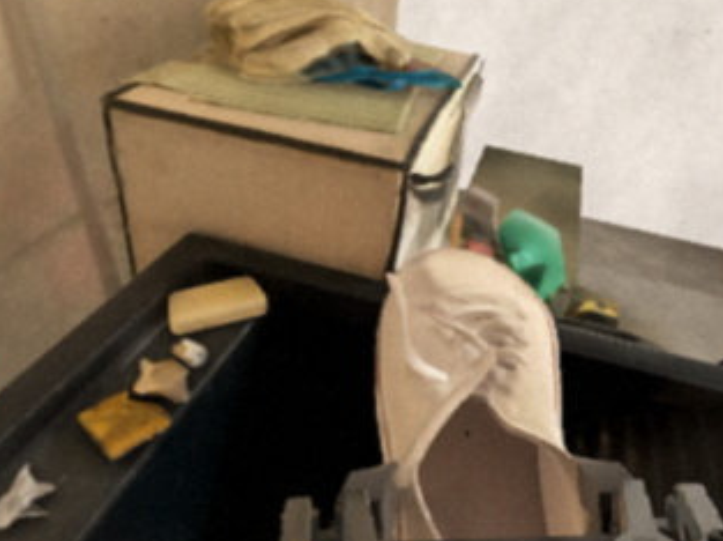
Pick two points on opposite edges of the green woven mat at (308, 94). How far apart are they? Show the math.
Real span ≈ 28.9 cm
Opposite edges: (159, 64), (406, 114)
Span in pixels = √((406 − 159)² + (114 − 64)²) = 252 px
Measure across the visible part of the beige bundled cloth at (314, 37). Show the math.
Real span ≈ 27.5 cm
Opposite edges: (208, 31), (413, 44)
Span in pixels = √((413 − 208)² + (44 − 31)²) = 205 px
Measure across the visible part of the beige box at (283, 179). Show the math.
Real span ≈ 37.5 cm
Opposite edges: (118, 198), (461, 160)
Span in pixels = √((461 − 118)² + (198 − 160)²) = 345 px
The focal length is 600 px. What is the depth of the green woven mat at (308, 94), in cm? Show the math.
Depth = focal length × real span ÷ span in pixels = 600 × 28.9 ÷ 252 = 68.8 cm
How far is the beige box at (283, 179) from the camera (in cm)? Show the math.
Depth = focal length × real span ÷ span in pixels = 600 × 37.5 ÷ 345 = 65.2 cm
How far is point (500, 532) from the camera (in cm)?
21.7
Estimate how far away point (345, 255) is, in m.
0.625
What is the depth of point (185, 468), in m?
0.516
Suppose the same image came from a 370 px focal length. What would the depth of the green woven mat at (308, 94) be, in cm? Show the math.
Depth = focal length × real span ÷ span in pixels = 370 × 28.9 ÷ 252 = 42.4 cm
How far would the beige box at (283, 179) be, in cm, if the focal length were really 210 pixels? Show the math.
Depth = focal length × real span ÷ span in pixels = 210 × 37.5 ÷ 345 = 22.8 cm
